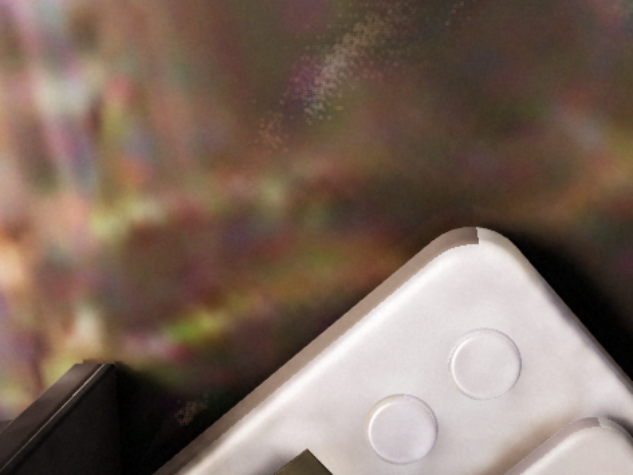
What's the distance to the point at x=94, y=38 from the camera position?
12.1 cm.

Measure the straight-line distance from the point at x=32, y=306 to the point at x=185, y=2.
Best guess: 4.2 cm.

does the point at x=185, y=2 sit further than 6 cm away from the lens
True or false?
true

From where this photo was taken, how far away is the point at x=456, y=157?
Its depth is about 11.9 cm.

